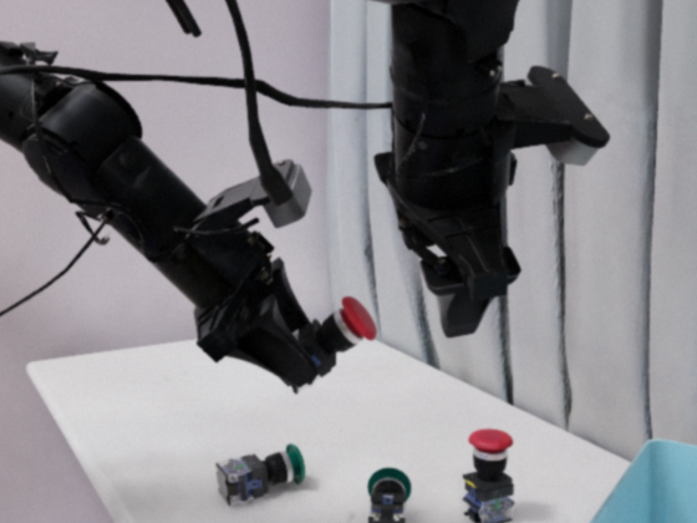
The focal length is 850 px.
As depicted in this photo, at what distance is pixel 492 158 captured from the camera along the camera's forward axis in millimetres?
458

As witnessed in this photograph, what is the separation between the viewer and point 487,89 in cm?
43.3

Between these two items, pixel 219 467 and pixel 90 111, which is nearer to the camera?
pixel 90 111

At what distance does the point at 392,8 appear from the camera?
418 mm

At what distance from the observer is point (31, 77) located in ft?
1.856

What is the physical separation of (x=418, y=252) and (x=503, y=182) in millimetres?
62

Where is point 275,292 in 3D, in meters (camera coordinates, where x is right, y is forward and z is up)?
(-0.055, 0.645, -0.023)

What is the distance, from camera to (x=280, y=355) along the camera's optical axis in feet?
2.008

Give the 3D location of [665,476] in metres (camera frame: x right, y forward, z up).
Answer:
(0.247, 0.658, -0.168)

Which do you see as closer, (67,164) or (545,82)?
(545,82)

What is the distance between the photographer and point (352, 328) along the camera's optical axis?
24.37 inches

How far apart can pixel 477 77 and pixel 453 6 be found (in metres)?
0.052

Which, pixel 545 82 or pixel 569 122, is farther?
pixel 545 82

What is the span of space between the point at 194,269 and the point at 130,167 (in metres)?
0.081

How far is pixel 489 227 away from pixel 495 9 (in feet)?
0.408

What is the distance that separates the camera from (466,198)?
47.8 centimetres

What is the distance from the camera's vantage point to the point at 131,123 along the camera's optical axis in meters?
0.575
